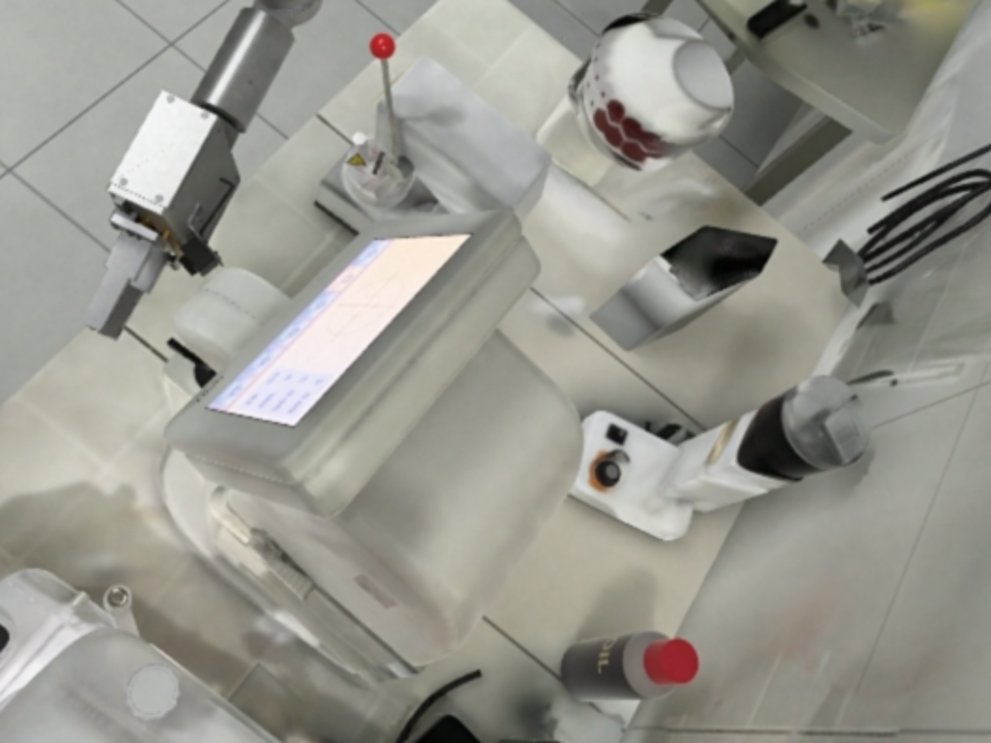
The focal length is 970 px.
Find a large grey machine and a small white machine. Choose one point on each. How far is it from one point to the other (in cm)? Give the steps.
Large grey machine: pixel (374, 400), depth ≈ 48.1 cm
Small white machine: pixel (655, 494), depth ≈ 94.9 cm
Gap across the image ≈ 26.2 cm
Depth gap = 94.9 - 48.1 = 46.8 cm
Total distance = √(gap across the image² + depth gap²) = √(26.2² + 46.8²) = 53.6 cm
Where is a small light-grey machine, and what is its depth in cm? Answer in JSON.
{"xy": [472, 141], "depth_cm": 84.5}
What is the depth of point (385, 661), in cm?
70.4
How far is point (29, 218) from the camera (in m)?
1.784
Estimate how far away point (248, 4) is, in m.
2.119
